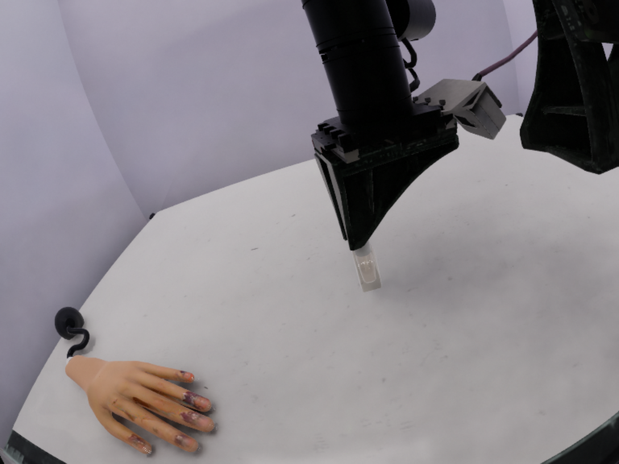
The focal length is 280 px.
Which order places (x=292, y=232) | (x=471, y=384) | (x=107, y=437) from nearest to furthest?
1. (x=471, y=384)
2. (x=107, y=437)
3. (x=292, y=232)

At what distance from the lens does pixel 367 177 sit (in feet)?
0.626

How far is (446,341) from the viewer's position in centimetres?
20.0

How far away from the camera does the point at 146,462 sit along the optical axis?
16.0 centimetres

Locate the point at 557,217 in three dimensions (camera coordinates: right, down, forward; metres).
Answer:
(0.313, -0.019, 0.260)

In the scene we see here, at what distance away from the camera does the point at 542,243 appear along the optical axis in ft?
0.787

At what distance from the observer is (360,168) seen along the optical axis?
0.584 feet

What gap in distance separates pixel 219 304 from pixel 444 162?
45.0 cm

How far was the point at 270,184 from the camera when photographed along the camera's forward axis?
64.0cm

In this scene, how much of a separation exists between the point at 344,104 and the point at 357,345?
191mm

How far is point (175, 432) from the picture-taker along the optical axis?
0.169 meters

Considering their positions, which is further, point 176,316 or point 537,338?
point 176,316

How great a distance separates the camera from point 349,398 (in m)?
0.187

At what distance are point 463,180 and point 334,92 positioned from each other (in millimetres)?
322

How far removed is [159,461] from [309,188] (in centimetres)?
49.6

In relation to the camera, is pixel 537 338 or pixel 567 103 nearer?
pixel 567 103

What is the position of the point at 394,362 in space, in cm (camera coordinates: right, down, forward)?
(6.8, 10.3, 20.2)
